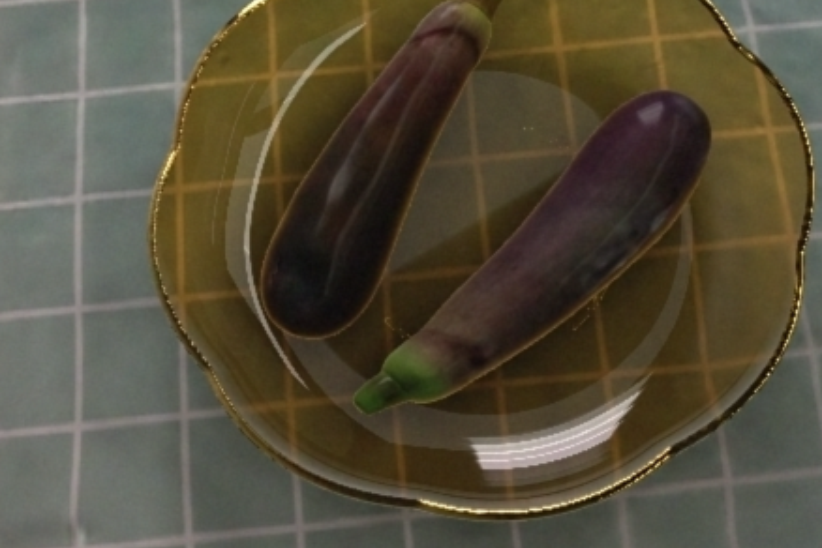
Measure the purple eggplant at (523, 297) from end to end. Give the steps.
Real span ≈ 14.9 cm
Endpoints: (427, 403), (699, 105)
Apparent span = √((699 - 427)² + (403 - 105)²) = 403 px
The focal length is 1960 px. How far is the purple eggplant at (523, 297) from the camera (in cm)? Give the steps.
Distance = focal length · real span / apparent span = 1960 · 14.9 / 403 = 72.5 cm
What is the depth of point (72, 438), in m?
0.72
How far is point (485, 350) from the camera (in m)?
0.70
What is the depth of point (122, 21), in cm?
81.1
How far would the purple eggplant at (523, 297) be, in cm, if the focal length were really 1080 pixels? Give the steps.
Distance = focal length · real span / apparent span = 1080 · 14.9 / 403 = 39.9 cm
